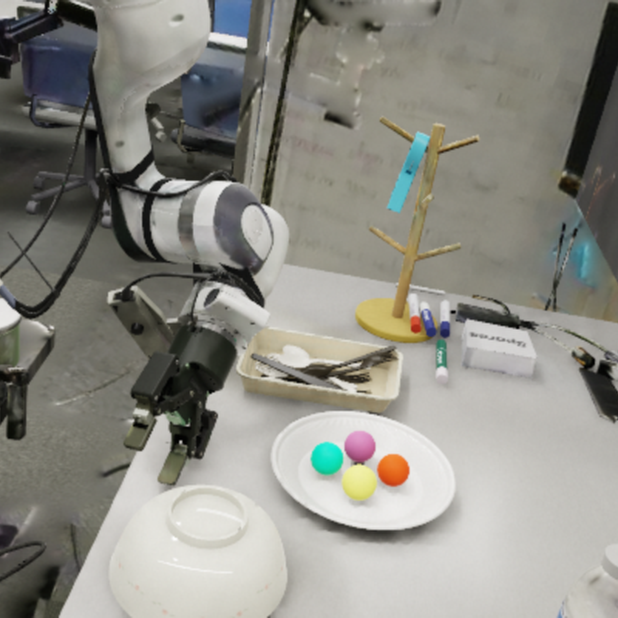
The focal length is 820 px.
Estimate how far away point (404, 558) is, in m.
0.89
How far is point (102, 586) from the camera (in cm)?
78.6
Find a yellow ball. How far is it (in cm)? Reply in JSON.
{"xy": [362, 476], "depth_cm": 93.9}
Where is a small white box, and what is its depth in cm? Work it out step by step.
Location: (498, 343)
Opposite edges: (461, 342), (537, 357)
Apparent size = √((537 - 461)² + (357 - 342)²) = 77 px
Physical size ≈ 12.2 cm
Depth = focal length · physical size / apparent size = 820 · 12.2 / 77 = 129.9 cm
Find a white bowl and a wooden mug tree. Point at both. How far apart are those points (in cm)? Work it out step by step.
White bowl: pixel (196, 553), depth ≈ 75.3 cm
Wooden mug tree: pixel (394, 325), depth ≈ 136.6 cm
Offset in the image plane ≈ 30.8 cm
Depth offset = 136.6 - 75.3 = 61.3 cm
Straight-line distance = √(offset in the image plane² + depth offset²) = √(30.8² + 61.3²) = 68.6 cm
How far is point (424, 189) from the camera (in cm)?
129.2
